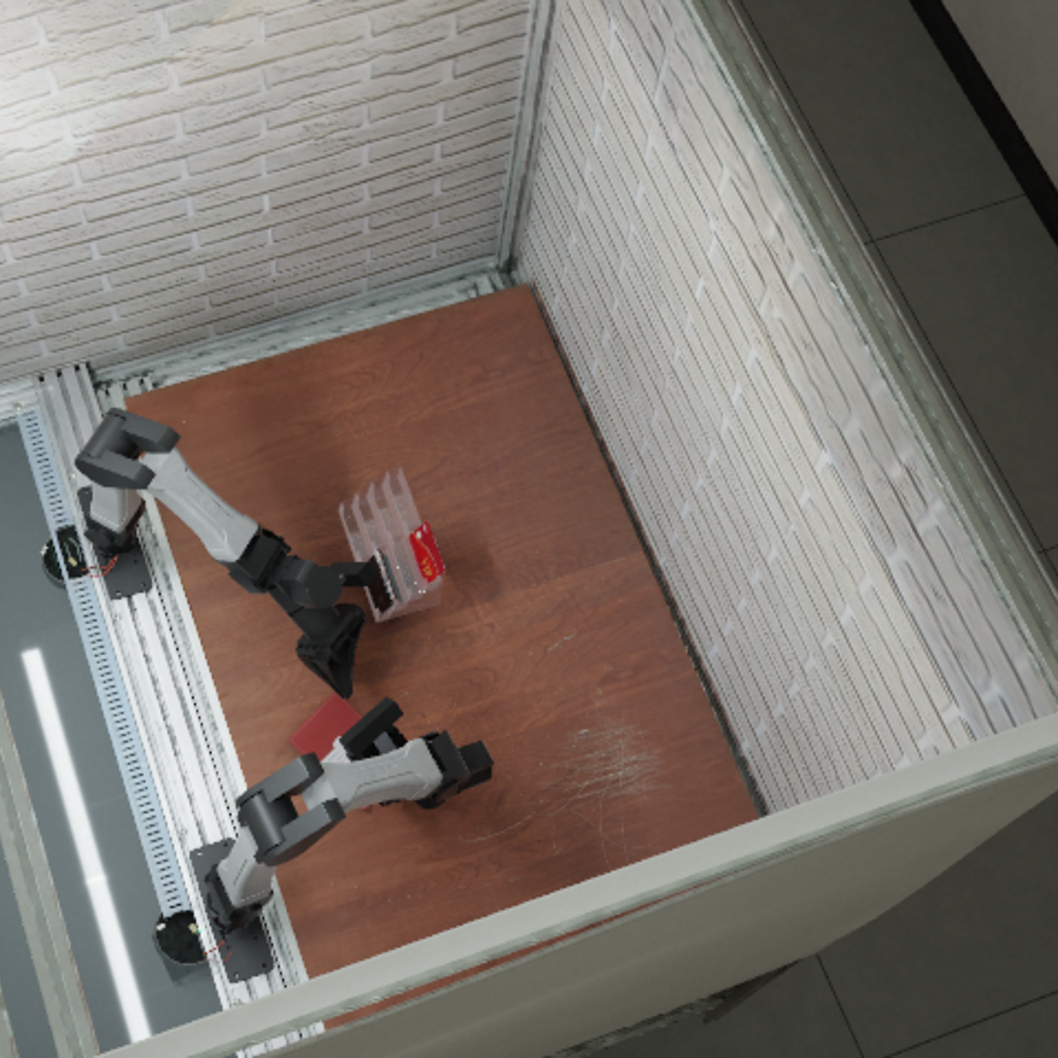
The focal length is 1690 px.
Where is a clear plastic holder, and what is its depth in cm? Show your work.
Location: (386, 523)
Opposite edges: (369, 487), (412, 612)
Size in the image = √((412 − 369)² + (612 − 487)²) = 132 px
Physical size ≈ 20.5 cm
Depth = focal length × physical size / size in the image = 1690 × 20.5 / 132 = 262.5 cm
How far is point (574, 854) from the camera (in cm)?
243.9
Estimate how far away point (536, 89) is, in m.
2.459
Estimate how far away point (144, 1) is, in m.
2.061
